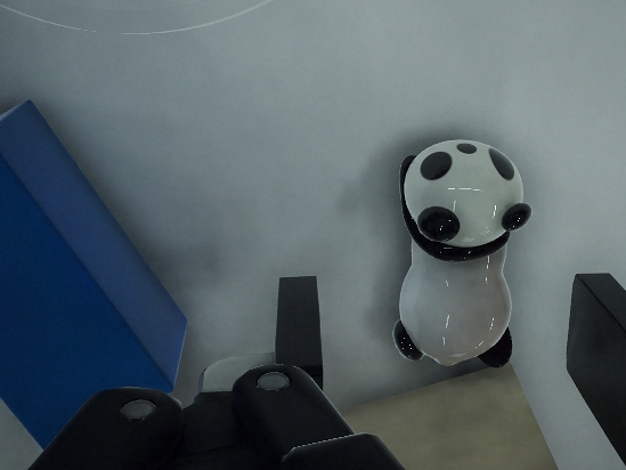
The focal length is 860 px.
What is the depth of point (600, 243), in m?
0.196
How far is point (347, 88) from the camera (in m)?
0.181
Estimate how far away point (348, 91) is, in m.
0.181
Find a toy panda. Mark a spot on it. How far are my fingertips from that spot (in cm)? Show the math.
Where the fingertips would meet: at (440, 312), depth ≈ 17.3 cm
Toy panda: at (449, 195), depth ≈ 16.9 cm
Forward = object depth - fingertip depth = 16.9 - 17.3 = -0.4 cm
Right of the fingertips ≈ 0.1 cm
Down from the fingertips ≈ -2.3 cm
Distance = √(forward² + right² + down²) = √((-0.4)² + 0.1² + (-2.3)²) = 2.3 cm
